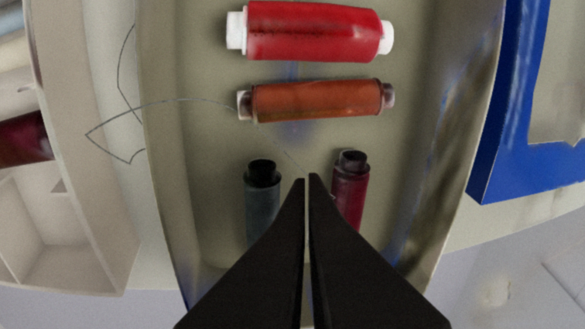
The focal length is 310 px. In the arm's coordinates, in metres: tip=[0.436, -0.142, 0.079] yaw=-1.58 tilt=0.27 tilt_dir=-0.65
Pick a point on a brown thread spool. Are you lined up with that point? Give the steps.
Brown thread spool: at (307, 101)
Going straight down, the gripper lands at: (297, 159)
Offset right in the image: about 0.002 m
Offset up in the image: about 0.030 m
Image right, in the arm's axes = (cos(yaw), sin(yaw)) = (cos(-1.58), sin(-1.58)) = (-0.009, -1.000)
Image up, in the arm's axes = (-sin(yaw), cos(yaw)) = (1.000, -0.009)
Move = offset right * image right + offset up * image up = 0.002 * (-0.009, -1.000) + 0.030 * (1.000, -0.009) = (0.030, -0.002) m
Goal = tip + move = (0.436, -0.142) + (0.030, -0.002) = (0.466, -0.144) m
Length of the move = sqrt(0.030^2 + (-0.002)^2) = 0.030 m
Lined up (within 0.02 m)? 0.030 >= 0.02, so no
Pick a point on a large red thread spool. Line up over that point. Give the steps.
Large red thread spool: at (308, 29)
Going straight down, the gripper lands at: (297, 159)
Offset right in the image: about 0.000 m
Offset up in the image: about 0.056 m
Image right, in the arm's axes = (cos(yaw), sin(yaw)) = (cos(-1.58), sin(-1.58)) = (-0.009, -1.000)
Image up, in the arm's axes = (-sin(yaw), cos(yaw)) = (1.000, -0.009)
Move = offset right * image right + offset up * image up = 0.000 * (-0.009, -1.000) + 0.056 * (1.000, -0.009) = (0.056, -0.001) m
Goal = tip + move = (0.436, -0.142) + (0.056, -0.001) = (0.492, -0.143) m
Length of the move = sqrt(0.056^2 + (-0.001)^2) = 0.056 m
Lined up to begin with (within 0.02 m)? 0.056 >= 0.02, so no
